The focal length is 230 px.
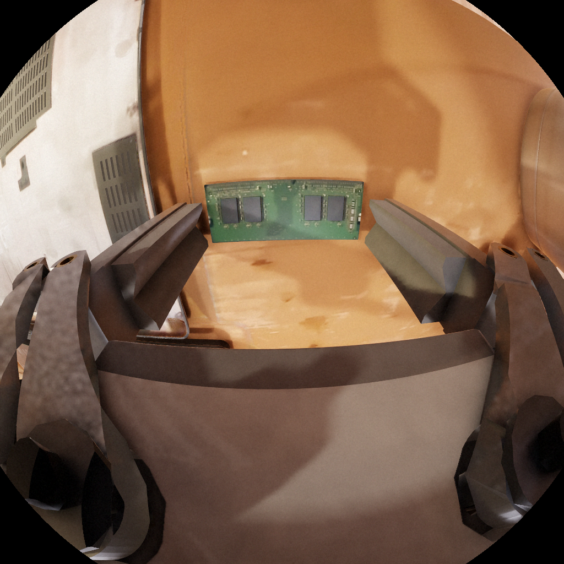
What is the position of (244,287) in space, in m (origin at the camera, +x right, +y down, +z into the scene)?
(-0.020, 0.003, 0.124)

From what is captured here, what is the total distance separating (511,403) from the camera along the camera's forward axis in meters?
0.011

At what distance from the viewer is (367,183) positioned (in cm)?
9.4

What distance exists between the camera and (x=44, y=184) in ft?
0.258

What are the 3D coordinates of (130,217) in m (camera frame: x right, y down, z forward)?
(-0.076, -0.032, 0.097)

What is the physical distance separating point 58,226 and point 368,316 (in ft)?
0.678

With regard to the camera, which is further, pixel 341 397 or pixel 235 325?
pixel 235 325

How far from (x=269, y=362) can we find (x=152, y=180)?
0.349 feet

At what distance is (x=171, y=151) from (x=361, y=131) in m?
0.083

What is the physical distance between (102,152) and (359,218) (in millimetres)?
131

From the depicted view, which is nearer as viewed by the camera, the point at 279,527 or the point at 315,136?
the point at 279,527

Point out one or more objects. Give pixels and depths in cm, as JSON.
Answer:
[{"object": "green ram module", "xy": [259, 211], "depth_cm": 9.9}]

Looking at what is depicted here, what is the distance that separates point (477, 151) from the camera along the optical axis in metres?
0.078

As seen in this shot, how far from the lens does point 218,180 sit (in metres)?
0.093

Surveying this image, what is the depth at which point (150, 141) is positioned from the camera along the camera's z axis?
0.080 m

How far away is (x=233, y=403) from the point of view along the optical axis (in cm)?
1.8

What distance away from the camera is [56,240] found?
99mm

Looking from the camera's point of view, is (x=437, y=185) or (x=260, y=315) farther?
(x=260, y=315)
